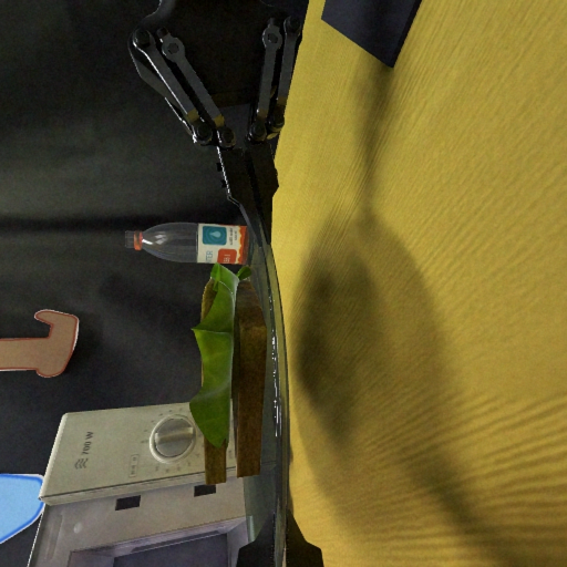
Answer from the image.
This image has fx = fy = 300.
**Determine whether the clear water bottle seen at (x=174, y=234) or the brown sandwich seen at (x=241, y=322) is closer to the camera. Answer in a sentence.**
The brown sandwich is closer.

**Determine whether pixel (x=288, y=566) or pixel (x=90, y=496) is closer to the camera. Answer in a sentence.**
Pixel (x=288, y=566) is closer.

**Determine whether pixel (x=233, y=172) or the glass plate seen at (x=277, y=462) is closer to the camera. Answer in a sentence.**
The glass plate seen at (x=277, y=462) is closer.

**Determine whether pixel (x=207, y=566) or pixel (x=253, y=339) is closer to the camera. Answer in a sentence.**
Pixel (x=253, y=339) is closer.

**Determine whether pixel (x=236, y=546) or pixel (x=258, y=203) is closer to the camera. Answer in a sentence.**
Pixel (x=258, y=203) is closer.

